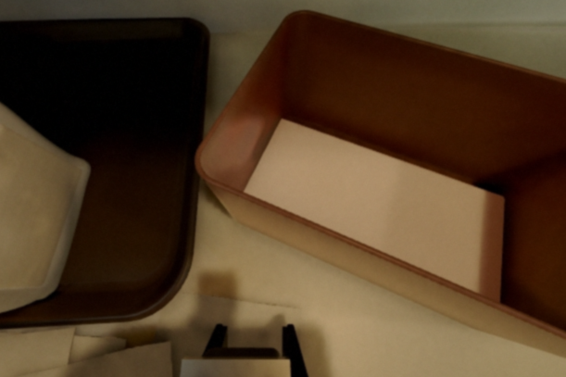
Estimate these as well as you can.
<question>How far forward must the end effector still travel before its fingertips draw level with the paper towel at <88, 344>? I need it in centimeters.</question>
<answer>The paper towel at <88, 344> is 1.3 centimeters ahead.</answer>
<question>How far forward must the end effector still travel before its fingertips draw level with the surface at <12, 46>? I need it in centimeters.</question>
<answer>The surface at <12, 46> is 12.9 centimeters ahead.</answer>
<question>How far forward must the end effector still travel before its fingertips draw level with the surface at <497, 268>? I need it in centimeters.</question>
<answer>The surface at <497, 268> is 2.2 centimeters ahead.</answer>
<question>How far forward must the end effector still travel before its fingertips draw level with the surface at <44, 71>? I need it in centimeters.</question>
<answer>The surface at <44, 71> is 11.3 centimeters ahead.</answer>
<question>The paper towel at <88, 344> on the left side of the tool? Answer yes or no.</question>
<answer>Yes</answer>
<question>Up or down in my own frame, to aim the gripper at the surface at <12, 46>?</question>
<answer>Move the gripper up.</answer>
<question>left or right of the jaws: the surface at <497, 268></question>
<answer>Confirmed: right.</answer>
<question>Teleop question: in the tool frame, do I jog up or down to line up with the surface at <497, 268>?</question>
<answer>Move up.</answer>
